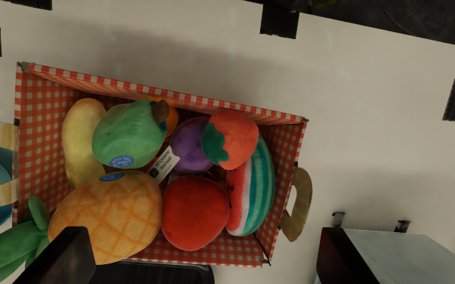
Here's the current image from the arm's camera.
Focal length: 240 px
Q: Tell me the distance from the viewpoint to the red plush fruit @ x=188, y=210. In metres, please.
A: 0.235
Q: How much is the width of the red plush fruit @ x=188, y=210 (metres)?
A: 0.072
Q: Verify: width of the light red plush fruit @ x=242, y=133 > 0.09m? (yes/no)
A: No
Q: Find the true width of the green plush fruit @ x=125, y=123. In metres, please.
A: 0.066
